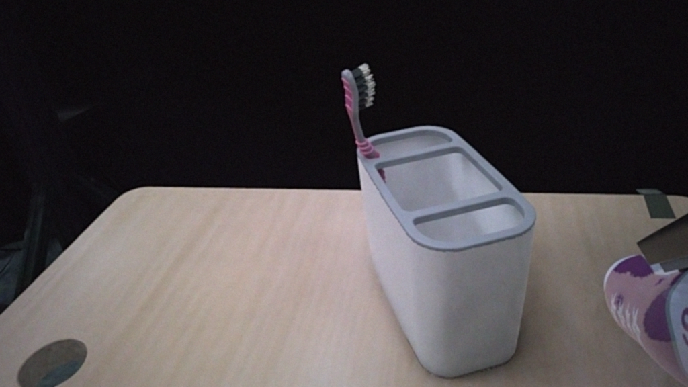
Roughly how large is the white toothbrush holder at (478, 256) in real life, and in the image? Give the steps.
True span ≈ 18.2 cm
Opposite edges: (437, 127), (474, 373)
Span in the image = √((474 - 437)² + (373 - 127)²) = 249 px
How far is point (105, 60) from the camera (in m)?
1.535
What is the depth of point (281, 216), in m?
0.539
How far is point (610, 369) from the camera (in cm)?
34.7
